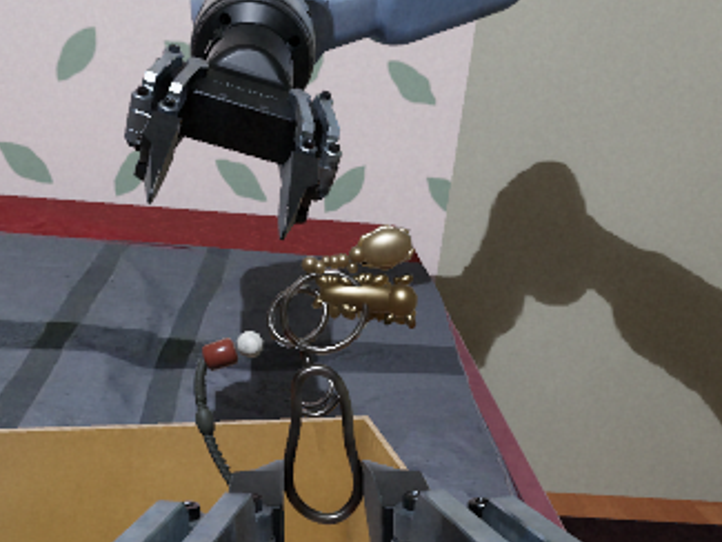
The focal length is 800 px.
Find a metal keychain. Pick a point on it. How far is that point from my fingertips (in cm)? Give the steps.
Where the fingertips would meet: pixel (321, 468), depth ≈ 23.6 cm
Metal keychain: pixel (376, 296), depth ≈ 21.6 cm
Forward = object depth - fingertip depth = 21.6 - 23.6 = -2.0 cm
Right of the fingertips ≈ 1.4 cm
Down from the fingertips ≈ -4.9 cm
Straight-line distance = √(forward² + right² + down²) = √((-2.0)² + 1.4² + (-4.9)²) = 5.5 cm
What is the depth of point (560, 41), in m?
1.16
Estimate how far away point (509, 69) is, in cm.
117.1
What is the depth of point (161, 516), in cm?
14.5
